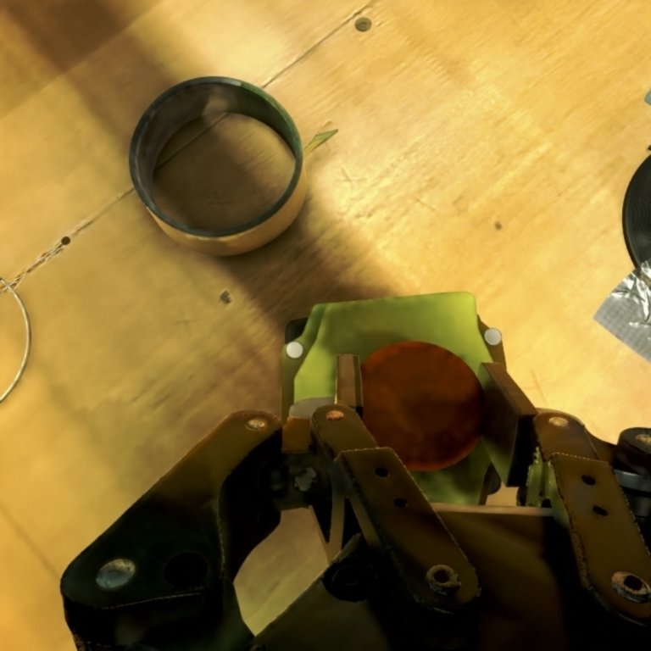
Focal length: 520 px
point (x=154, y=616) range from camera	74 millimeters
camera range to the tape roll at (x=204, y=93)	259 millimeters
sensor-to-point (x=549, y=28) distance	287 millimeters
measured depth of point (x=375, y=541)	83 millimeters
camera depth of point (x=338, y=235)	266 millimeters
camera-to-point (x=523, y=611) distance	78 millimeters
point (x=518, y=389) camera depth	148 millimeters
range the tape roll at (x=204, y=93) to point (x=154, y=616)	245 millimeters
